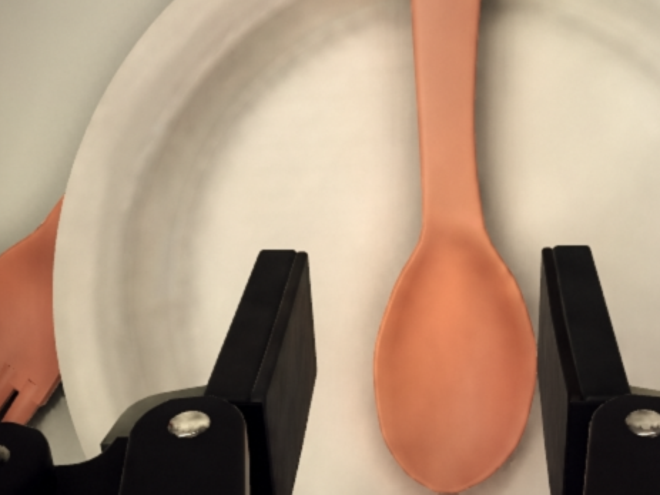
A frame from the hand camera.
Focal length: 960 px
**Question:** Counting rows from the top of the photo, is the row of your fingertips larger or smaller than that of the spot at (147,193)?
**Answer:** larger

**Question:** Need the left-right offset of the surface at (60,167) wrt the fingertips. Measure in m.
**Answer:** 0.086 m left

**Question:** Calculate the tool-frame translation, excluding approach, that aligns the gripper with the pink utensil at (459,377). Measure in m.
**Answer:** 0.007 m right, then 0.047 m down

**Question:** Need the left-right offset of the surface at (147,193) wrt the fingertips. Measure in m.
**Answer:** 0.061 m left

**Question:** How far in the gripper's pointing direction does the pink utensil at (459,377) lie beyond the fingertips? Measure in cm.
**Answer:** approx. 5.5 cm

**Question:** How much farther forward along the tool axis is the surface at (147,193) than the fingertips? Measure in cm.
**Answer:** approx. 6.6 cm

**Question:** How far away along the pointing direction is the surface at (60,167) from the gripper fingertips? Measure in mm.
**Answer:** approx. 84 mm

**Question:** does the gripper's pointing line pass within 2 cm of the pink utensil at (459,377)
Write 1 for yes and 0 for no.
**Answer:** 0

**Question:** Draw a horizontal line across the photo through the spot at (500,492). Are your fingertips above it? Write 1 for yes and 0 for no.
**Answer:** 1

